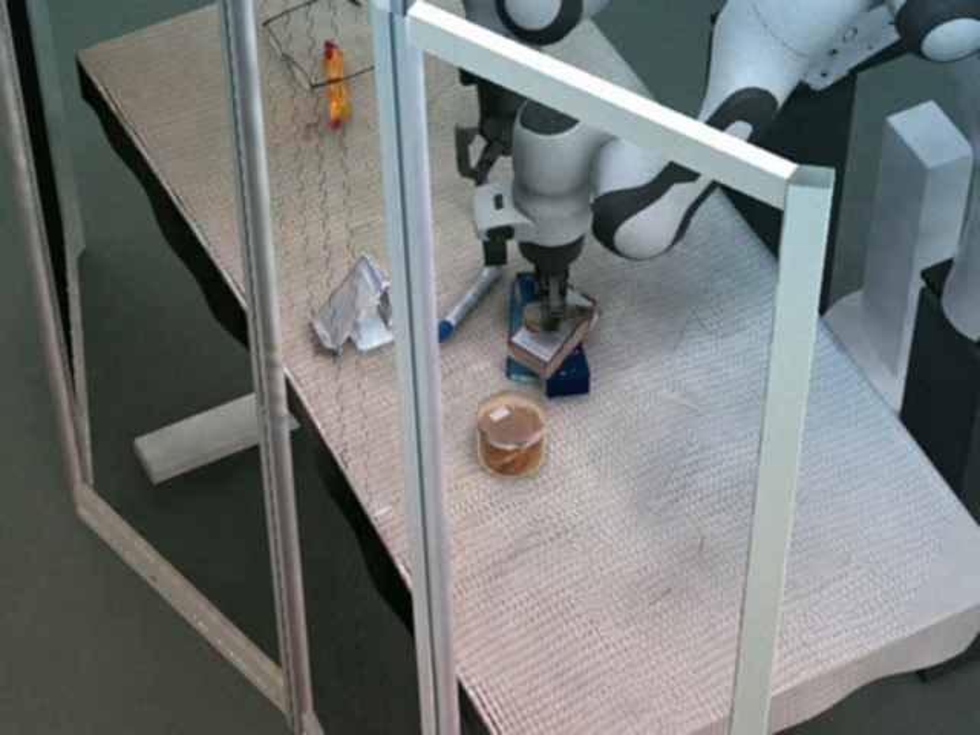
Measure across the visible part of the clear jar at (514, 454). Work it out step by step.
Actual size ≈ 7.6 cm
Opposite edges: (477, 454), (544, 454)
Apparent size = 544 - 477 = 67 px
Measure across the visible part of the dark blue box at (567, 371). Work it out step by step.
Actual size ≈ 5.7 cm
Opposite edges: (540, 380), (587, 366)
Apparent size = √((587 - 540)² + (380 - 366)²) = 49 px
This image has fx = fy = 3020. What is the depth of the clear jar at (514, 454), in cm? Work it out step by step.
Distance = focal length · actual size / apparent size = 3020 · 7.6 / 67 = 342.6 cm
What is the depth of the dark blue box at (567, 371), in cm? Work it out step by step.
Distance = focal length · actual size / apparent size = 3020 · 5.7 / 49 = 351.3 cm
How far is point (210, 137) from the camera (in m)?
3.785
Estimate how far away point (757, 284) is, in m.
3.626
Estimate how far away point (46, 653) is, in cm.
409.5
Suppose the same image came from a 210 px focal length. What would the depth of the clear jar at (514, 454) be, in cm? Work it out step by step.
Distance = focal length · actual size / apparent size = 210 · 7.6 / 67 = 23.8 cm
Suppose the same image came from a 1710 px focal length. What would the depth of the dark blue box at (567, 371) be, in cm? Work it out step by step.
Distance = focal length · actual size / apparent size = 1710 · 5.7 / 49 = 198.9 cm
